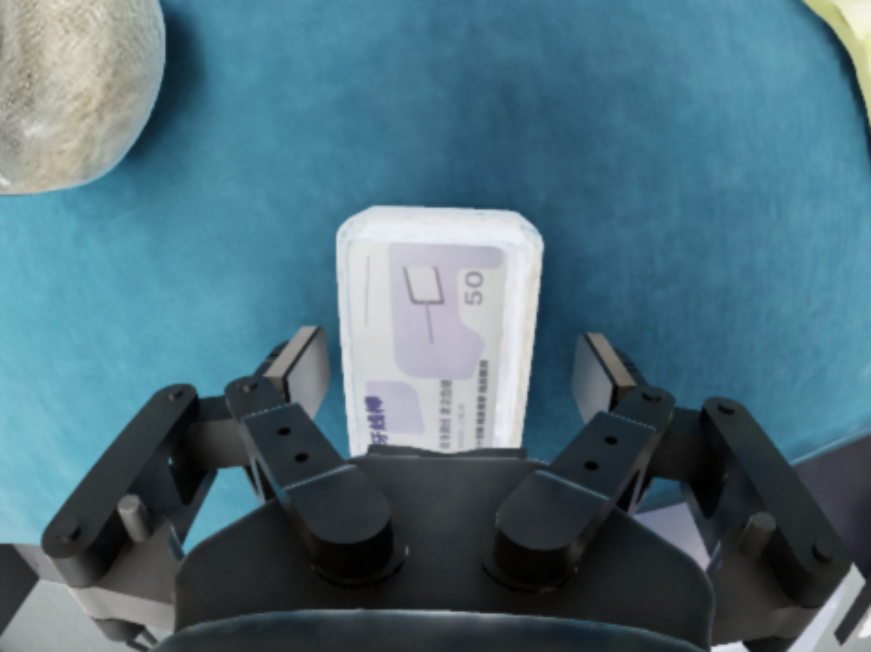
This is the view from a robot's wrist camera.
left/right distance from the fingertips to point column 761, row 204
About 11.7 cm right.
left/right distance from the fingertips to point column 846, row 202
About 16.5 cm right.
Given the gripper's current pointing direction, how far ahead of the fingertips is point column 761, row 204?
Still 1.8 cm.
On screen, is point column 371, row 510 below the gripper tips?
Yes.
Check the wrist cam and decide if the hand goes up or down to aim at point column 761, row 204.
In the picture, up.
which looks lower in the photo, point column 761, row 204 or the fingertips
In the photo, the fingertips appear lower than point column 761, row 204.
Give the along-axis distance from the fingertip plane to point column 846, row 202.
Looks like 1.8 cm.
